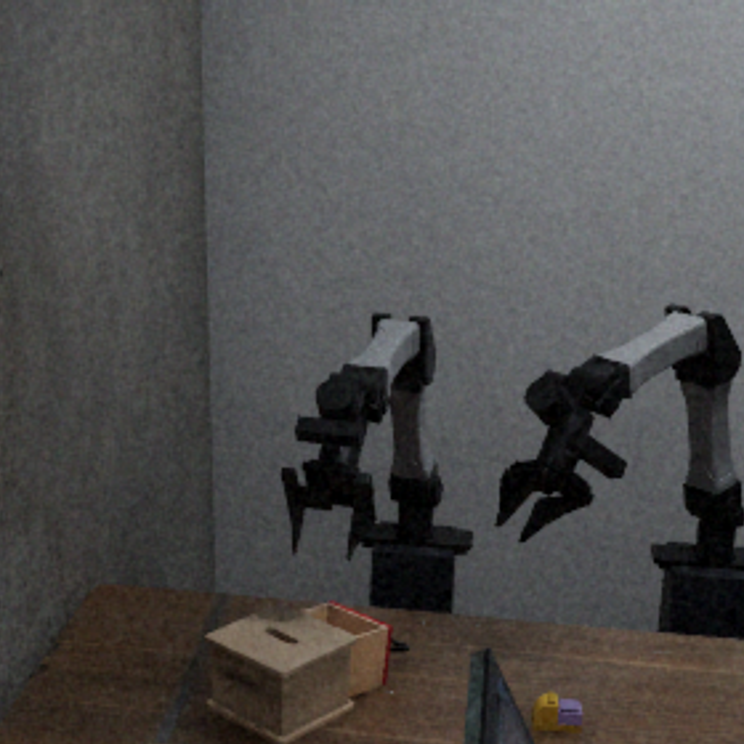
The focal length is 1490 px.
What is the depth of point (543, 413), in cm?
215.0
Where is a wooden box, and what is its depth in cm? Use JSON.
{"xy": [248, 686], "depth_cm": 199.2}
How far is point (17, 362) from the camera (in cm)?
204.5
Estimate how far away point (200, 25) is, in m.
2.968
